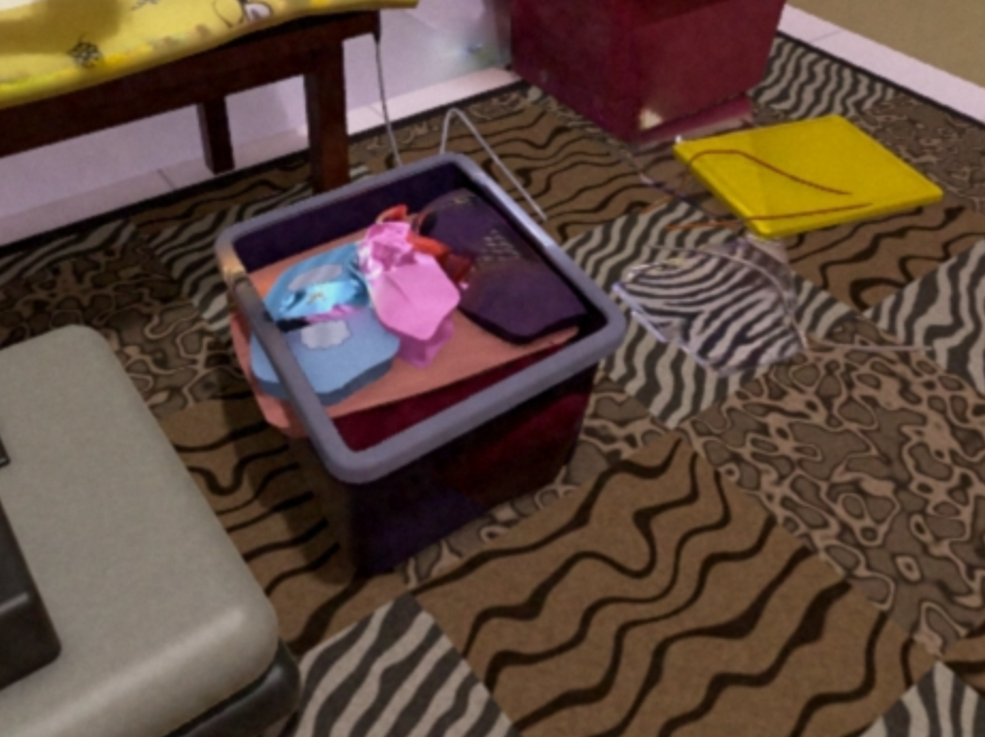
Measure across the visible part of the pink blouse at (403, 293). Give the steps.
Physical span ≈ 8.7 cm
Edge pixels: (374, 307), (444, 274)
Span in pixels = √((444 − 374)² + (307 − 274)²) = 77 px
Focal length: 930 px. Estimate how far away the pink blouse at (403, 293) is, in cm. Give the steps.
Distance from the camera = focal length × physical span / span in pixels = 930 × 8.7 / 77 = 105.1 cm
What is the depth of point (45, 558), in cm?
79.6
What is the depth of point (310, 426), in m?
0.879
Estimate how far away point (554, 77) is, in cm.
183.9
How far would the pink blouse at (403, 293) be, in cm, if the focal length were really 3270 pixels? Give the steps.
Distance from the camera = focal length × physical span / span in pixels = 3270 × 8.7 / 77 = 369.5 cm
